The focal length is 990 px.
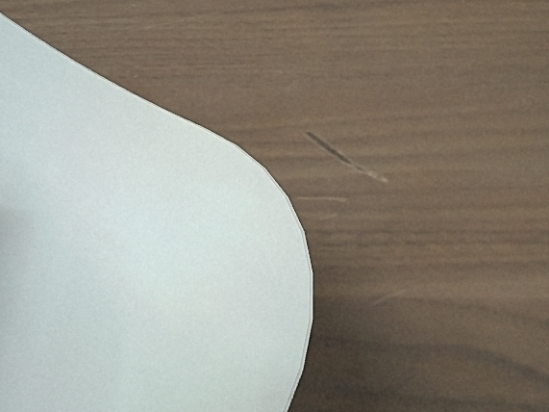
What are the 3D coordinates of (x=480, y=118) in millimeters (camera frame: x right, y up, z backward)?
(81, 34, -386)

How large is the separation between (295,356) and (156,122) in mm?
76

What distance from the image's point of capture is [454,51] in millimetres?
405

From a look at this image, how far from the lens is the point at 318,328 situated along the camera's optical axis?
343 millimetres

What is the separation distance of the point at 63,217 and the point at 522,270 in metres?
0.17

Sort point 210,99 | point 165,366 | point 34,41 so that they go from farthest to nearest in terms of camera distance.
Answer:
point 210,99 → point 34,41 → point 165,366

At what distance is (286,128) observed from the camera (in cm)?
38.9

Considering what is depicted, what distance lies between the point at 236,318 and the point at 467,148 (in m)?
0.18

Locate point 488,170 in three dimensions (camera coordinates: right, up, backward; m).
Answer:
(0.082, 0.013, -0.373)

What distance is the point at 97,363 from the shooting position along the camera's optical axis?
236 mm

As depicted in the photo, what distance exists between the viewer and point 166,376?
23.0 centimetres

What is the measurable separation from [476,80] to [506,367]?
4.86 inches

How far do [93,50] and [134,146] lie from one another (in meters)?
0.17

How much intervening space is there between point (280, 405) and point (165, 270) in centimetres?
5.2

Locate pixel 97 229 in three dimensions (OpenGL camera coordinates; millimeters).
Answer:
(-44, -6, -253)

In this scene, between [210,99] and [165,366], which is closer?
[165,366]

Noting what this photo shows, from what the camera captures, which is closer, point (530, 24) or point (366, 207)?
point (366, 207)

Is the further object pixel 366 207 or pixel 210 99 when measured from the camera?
pixel 210 99

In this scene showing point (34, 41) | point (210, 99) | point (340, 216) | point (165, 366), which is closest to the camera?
point (165, 366)

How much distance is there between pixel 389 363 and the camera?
335 millimetres

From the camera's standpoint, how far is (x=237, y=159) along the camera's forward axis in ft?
0.79

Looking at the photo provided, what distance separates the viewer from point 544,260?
1.153 ft

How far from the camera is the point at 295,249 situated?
22.3 cm
